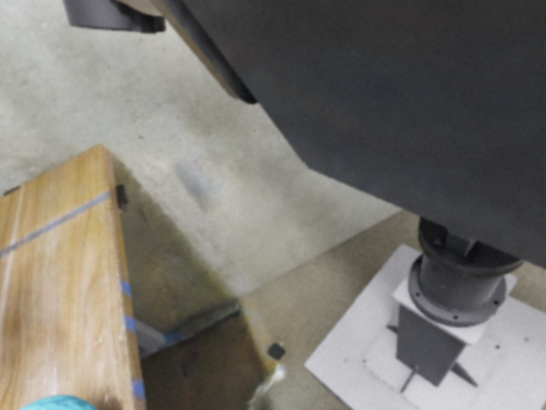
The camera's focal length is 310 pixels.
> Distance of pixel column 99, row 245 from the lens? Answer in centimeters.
56.1 centimetres
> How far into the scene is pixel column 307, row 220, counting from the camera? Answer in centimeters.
125.9 centimetres
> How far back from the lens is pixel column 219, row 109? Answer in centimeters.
87.5 centimetres
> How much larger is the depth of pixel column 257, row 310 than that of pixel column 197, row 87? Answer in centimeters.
50.3 centimetres
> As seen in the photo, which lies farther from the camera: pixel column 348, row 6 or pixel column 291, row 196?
pixel column 291, row 196
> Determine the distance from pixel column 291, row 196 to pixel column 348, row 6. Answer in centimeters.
102.5 centimetres
